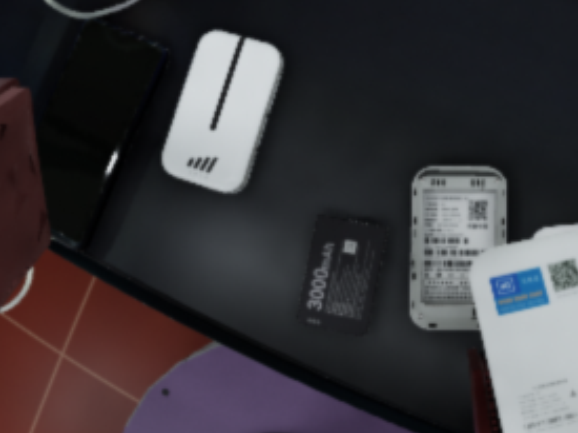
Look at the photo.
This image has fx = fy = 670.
| camera range gap point (53, 427) over the black rectangular slab near (78, 177) | 92 centimetres |
| camera depth of point (413, 209) | 43 centimetres |
| Euclidean point (370, 261)–the black rectangular slab near (78, 177) | 22 centimetres |
| point (370, 261) depth (from camera) | 44 centimetres |
| viewer distance to point (101, 64) | 47 centimetres |
| d(point (101, 64), point (53, 427)) | 116 centimetres |
